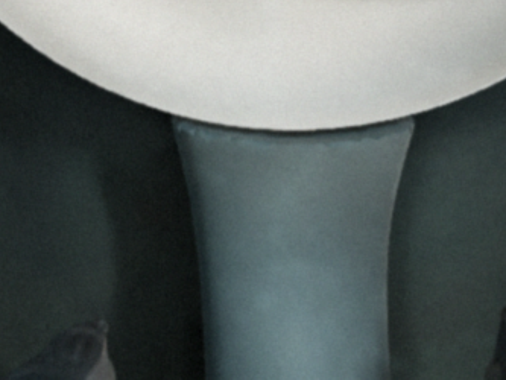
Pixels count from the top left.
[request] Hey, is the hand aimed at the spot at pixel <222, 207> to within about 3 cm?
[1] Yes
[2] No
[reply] [1] Yes
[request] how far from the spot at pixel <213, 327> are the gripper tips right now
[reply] 1.2 cm
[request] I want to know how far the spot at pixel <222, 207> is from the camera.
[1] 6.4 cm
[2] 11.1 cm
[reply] [2] 11.1 cm
